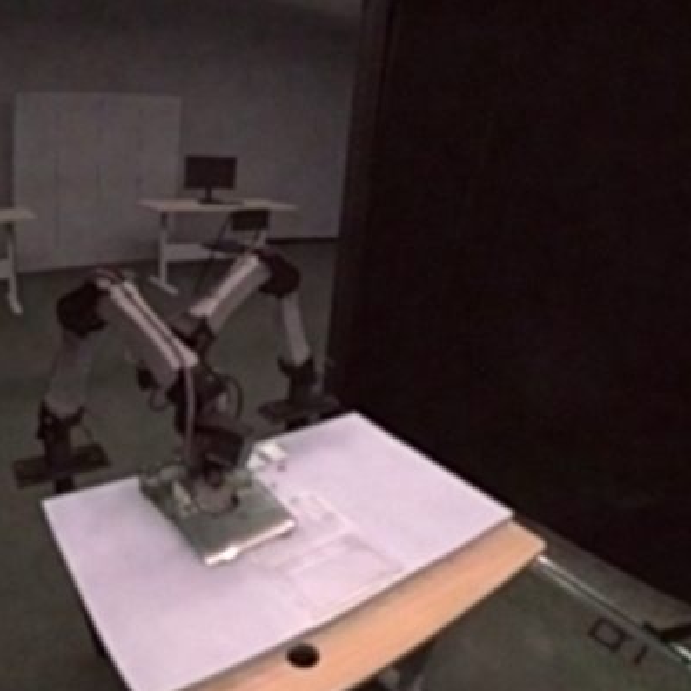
Report the depth difference of pixel (117,399) with respect to pixel (559,122). [meters] A rough figure will do. Just the number. 1.0
Could you work out the distance between pixel (117,399) and pixel (601,418) (meters)? A rough figure will do. Just the number. 2.2
How far is pixel (601,418) from where the picture was taken (meters)? A rough figure will do. Just the number. 1.6
